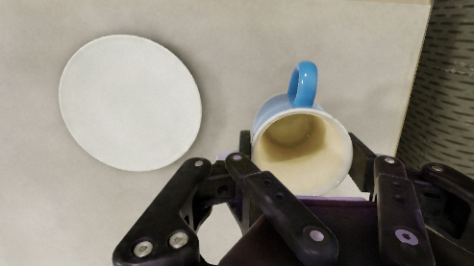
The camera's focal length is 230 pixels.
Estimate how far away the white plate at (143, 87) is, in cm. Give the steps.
Physical span ≈ 14.0 cm
Edges: (77, 50), (182, 155)
Span in the image = sqrt((182 - 77)^2 + (155 - 50)^2) = 148 px
Depth = focal length * physical span / span in the image = 230 * 14.0 / 148 = 21.8 cm
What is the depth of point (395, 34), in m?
0.22
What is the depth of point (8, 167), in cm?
26.9
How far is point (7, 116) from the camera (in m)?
0.25
